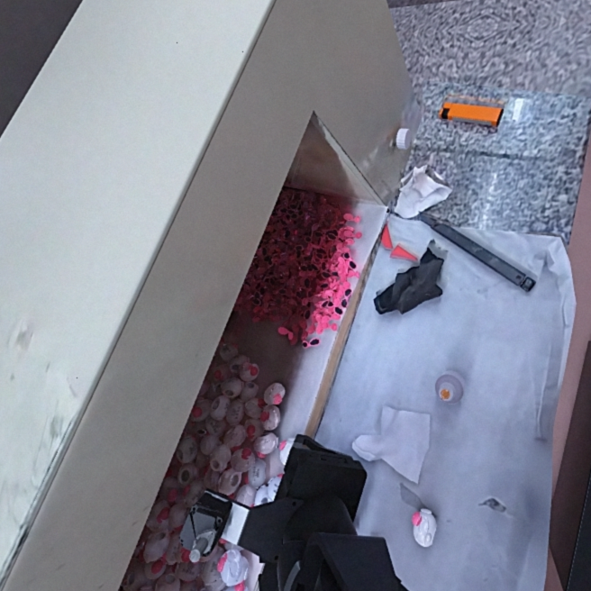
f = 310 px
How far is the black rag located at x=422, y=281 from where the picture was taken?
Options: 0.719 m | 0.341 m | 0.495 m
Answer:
0.341 m
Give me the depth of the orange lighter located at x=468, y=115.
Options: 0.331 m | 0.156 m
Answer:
0.331 m
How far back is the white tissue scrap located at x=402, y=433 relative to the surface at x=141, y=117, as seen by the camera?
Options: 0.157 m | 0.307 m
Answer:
0.157 m
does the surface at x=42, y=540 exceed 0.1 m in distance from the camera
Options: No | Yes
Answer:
Yes
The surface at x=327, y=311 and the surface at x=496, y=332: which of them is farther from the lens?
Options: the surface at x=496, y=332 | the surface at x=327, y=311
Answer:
the surface at x=327, y=311
